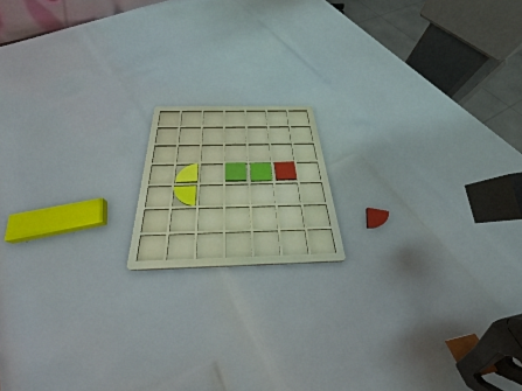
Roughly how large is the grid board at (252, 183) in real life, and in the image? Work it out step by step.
True size ≈ 21.9 cm
Edges: (140, 188), (328, 180)
Apparent size = √((328 − 140)² + (188 − 180)²) = 188 px
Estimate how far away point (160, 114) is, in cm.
30.2
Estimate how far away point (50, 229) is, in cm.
22.5
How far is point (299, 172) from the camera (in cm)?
27.2
